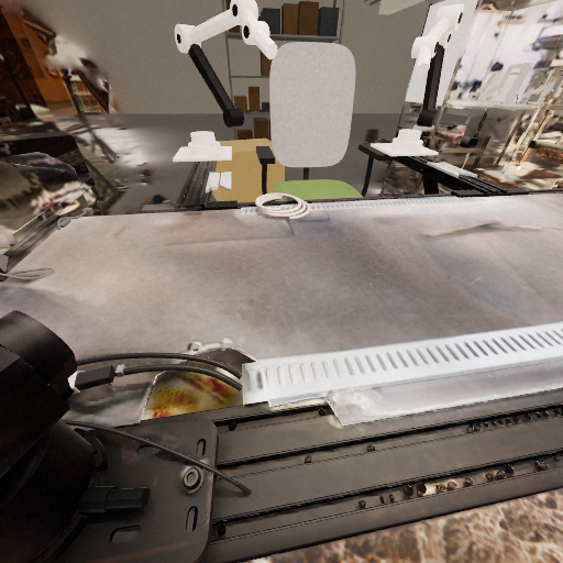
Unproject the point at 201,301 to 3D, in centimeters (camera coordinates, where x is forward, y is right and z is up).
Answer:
(30.5, -9.8, -2.5)

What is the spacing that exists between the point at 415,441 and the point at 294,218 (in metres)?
0.384

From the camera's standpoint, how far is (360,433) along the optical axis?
0.645 feet

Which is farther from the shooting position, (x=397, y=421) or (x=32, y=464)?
(x=397, y=421)

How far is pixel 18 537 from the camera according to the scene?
111mm

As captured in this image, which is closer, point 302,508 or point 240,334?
point 302,508

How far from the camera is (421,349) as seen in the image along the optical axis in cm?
25.4

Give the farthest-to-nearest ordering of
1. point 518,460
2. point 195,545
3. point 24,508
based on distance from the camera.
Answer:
1. point 518,460
2. point 195,545
3. point 24,508

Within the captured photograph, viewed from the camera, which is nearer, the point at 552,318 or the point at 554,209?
the point at 552,318

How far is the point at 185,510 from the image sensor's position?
5.68 inches

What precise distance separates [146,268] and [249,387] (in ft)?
0.788

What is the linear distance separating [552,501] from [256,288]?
30.0cm

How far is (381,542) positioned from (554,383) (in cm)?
21.6

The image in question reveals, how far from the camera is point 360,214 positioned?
0.506 metres

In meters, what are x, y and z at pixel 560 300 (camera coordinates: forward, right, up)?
(0.314, 0.353, -0.024)

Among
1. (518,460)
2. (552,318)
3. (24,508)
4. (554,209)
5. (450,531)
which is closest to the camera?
(24,508)

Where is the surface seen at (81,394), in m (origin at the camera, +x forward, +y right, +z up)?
(0.215, -0.172, -0.097)

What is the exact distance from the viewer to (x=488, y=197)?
1.942 feet

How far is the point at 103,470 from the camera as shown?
158 mm

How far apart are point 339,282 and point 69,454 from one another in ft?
0.969

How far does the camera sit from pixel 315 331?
10.67 inches

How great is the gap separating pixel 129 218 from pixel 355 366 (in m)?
0.484

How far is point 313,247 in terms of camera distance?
40.5 centimetres
